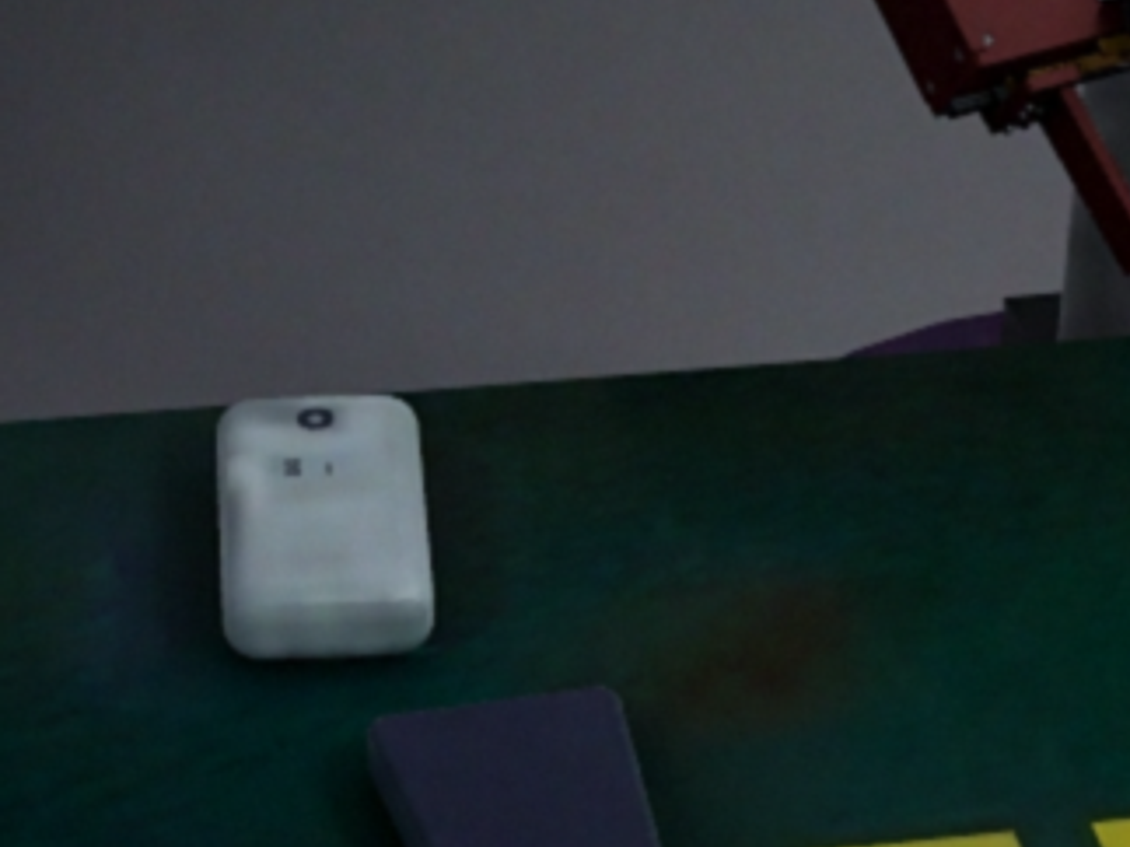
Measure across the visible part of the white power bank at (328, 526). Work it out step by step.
Physical size ≈ 7.2 cm
Edge pixels: (220, 530), (426, 523)
Size in pixels = √((426 − 220)² + (530 − 523)²) = 206 px
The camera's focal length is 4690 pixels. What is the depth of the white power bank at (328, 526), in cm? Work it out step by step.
Distance from the camera = focal length × physical size / size in pixels = 4690 × 7.2 / 206 = 163.9 cm
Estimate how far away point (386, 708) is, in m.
1.612
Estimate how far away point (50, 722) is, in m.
1.593
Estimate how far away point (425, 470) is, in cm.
176.1
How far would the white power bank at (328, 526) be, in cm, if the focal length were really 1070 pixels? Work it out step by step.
Distance from the camera = focal length × physical size / size in pixels = 1070 × 7.2 / 206 = 37.4 cm
